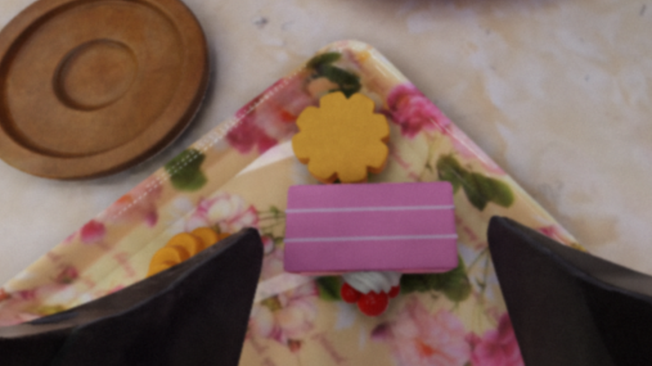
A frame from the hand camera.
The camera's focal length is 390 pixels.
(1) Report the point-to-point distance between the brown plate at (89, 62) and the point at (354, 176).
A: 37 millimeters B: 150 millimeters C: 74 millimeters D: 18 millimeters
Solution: B
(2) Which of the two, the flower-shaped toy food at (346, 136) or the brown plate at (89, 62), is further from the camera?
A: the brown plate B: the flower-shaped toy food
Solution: A
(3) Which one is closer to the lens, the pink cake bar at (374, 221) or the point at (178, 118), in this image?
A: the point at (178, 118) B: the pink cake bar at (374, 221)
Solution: B
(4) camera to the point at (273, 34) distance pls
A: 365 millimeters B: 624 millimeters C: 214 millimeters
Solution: C
